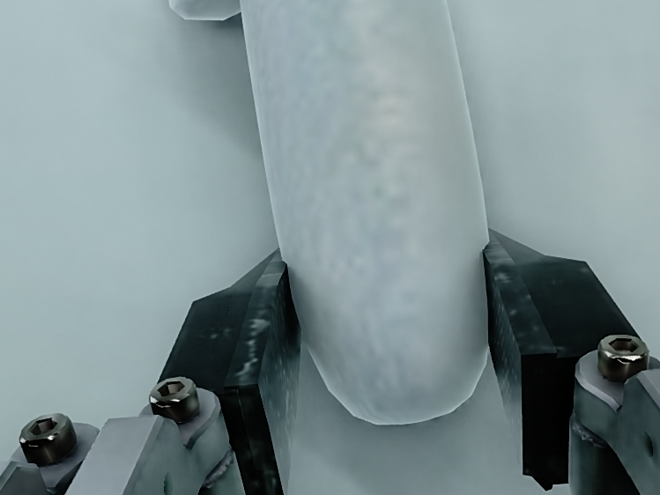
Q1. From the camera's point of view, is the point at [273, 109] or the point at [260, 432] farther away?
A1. point at [273, 109]

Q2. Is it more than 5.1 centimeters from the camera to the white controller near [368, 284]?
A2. Yes.

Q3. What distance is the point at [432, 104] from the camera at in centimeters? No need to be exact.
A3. 11

